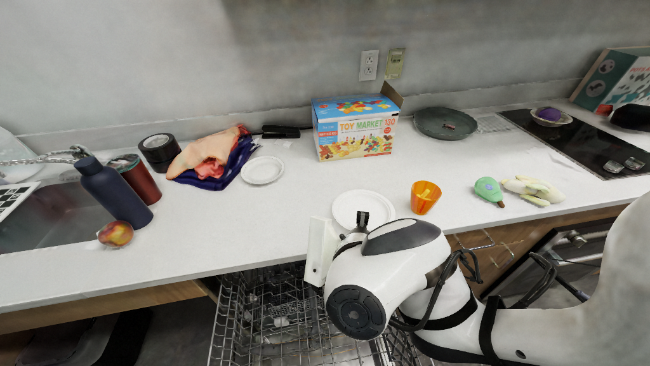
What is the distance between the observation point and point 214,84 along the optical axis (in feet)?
2.850

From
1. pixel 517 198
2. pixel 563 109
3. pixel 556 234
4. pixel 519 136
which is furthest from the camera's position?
pixel 563 109

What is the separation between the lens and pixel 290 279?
126.6 cm

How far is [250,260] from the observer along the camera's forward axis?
0.567 metres

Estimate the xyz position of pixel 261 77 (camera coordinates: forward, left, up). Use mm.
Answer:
(881, 245, 407)

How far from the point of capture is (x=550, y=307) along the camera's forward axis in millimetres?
1263

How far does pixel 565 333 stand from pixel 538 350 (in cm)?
2.8

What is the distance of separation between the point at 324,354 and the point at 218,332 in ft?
2.061

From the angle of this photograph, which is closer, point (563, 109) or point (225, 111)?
point (225, 111)

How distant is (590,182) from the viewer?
2.406ft

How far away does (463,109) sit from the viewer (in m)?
1.125

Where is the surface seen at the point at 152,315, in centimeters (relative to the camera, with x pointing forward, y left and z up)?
(128.1, 97.4, -74.5)

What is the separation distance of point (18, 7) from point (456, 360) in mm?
1301

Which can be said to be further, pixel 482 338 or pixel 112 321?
pixel 112 321

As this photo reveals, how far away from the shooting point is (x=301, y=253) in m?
0.578

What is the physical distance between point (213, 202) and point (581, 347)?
0.776 meters

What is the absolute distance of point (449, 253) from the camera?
28.1 centimetres
